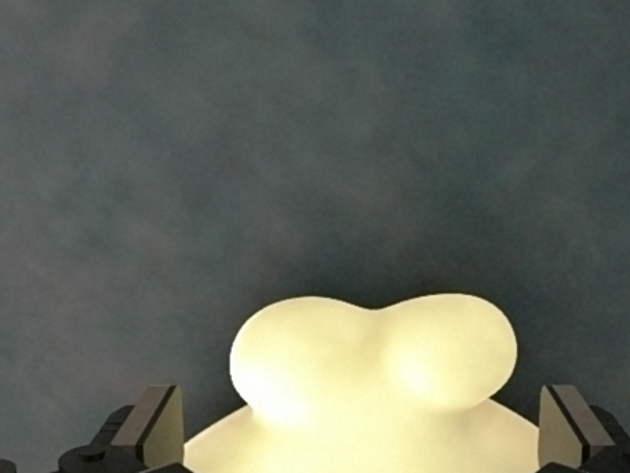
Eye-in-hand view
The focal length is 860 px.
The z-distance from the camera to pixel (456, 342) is 23.9cm.
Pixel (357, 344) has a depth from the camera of 24.4cm.
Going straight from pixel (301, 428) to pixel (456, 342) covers 5.3cm.
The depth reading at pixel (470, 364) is 24.0cm.
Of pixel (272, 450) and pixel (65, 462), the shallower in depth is pixel (65, 462).
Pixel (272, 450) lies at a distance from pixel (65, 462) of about 10.5cm.
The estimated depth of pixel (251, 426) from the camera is 26.4cm.
